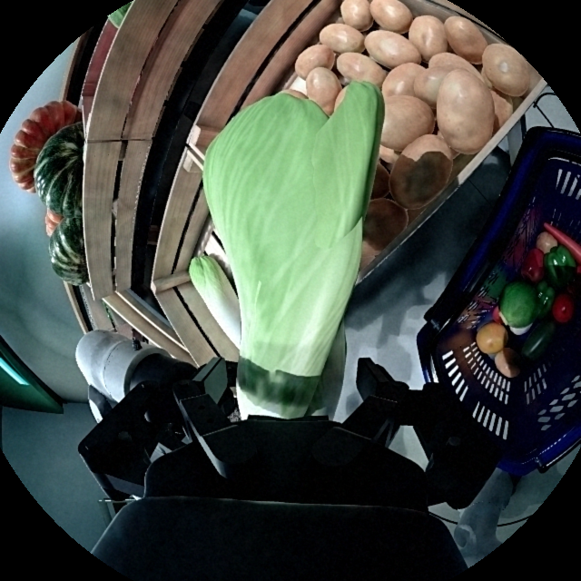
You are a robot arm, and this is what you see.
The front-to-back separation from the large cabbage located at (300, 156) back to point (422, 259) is 21.0 in.
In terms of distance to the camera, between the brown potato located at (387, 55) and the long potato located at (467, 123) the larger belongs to the brown potato.
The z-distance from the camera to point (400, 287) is 26.7 in.
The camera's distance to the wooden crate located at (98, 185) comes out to 10.6 in.
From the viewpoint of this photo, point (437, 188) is 6.6 in away.
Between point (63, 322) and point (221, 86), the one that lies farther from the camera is point (63, 322).
